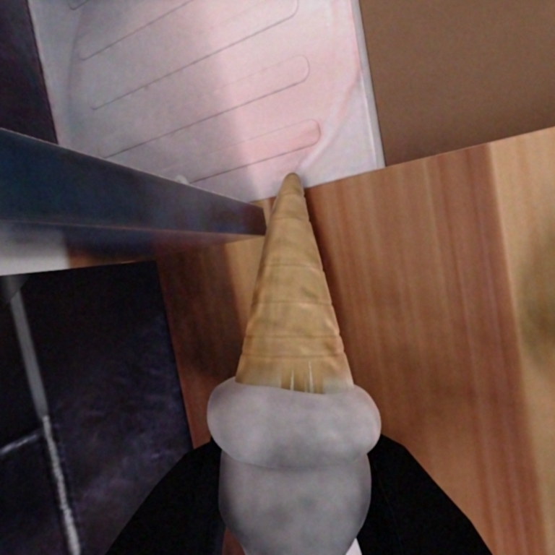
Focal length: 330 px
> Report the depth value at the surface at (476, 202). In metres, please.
0.083 m.
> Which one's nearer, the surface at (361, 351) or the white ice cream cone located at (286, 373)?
The white ice cream cone located at (286, 373).
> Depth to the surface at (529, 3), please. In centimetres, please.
15.2 cm.
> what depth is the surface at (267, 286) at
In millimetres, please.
78 mm.
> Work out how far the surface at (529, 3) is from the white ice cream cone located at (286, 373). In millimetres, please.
204 mm.
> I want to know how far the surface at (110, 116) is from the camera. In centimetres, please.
12.1 cm.
